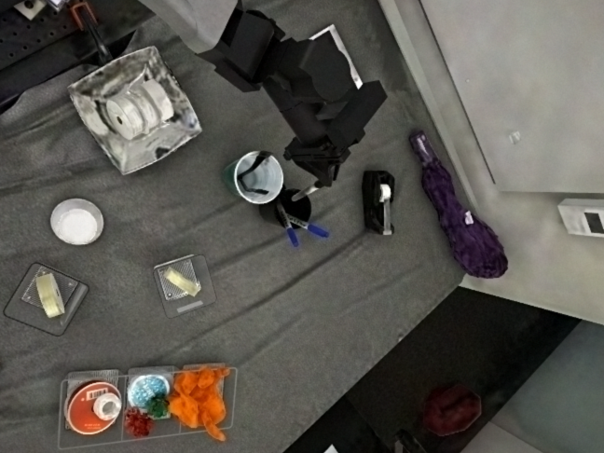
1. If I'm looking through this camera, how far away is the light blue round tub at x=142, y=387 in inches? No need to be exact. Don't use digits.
Thirty-five inches
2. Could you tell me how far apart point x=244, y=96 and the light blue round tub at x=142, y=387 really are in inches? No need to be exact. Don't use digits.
Twenty-five inches
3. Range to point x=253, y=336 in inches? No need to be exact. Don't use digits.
Forty-one inches
